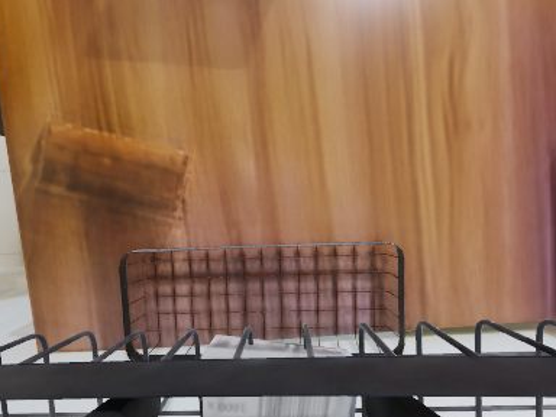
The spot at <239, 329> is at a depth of thirty-eight centimetres.
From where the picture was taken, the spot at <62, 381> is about seven centimetres away.
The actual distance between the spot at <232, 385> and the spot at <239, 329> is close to thirty-three centimetres.
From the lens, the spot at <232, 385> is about seven centimetres away.
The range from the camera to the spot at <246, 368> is eight centimetres.
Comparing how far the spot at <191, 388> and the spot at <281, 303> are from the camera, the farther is the spot at <281, 303>.
